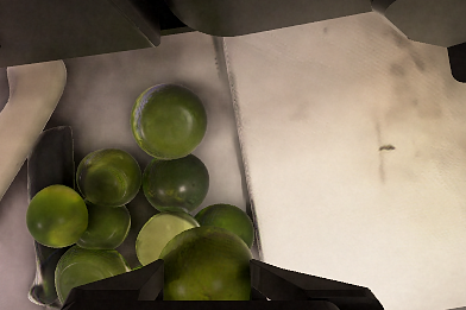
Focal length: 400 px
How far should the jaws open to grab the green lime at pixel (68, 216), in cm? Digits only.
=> 3.8
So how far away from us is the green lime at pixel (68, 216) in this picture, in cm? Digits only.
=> 24.5
